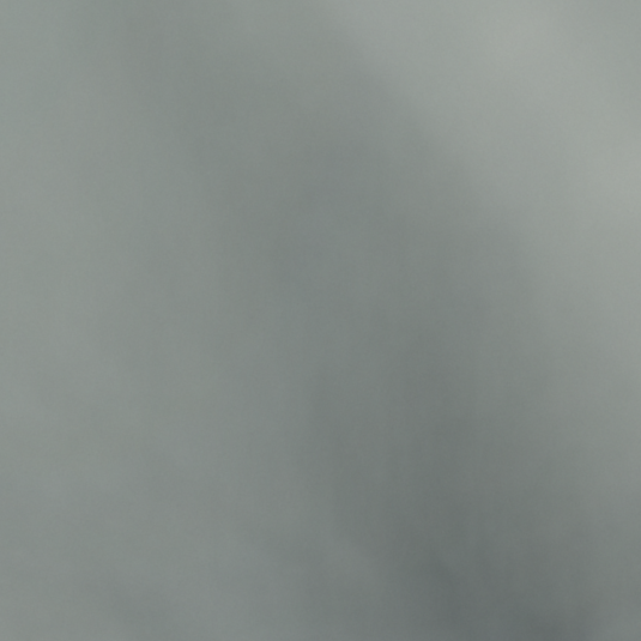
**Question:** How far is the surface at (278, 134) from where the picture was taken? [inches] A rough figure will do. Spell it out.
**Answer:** four inches

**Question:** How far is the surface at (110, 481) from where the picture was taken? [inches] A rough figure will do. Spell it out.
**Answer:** five inches

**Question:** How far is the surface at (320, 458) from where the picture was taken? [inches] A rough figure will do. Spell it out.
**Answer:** four inches

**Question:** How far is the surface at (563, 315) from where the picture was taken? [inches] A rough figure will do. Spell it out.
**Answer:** three inches

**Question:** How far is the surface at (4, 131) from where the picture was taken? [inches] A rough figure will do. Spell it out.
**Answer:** four inches

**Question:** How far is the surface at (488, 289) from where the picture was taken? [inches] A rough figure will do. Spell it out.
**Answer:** four inches

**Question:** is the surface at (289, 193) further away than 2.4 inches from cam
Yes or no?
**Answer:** yes

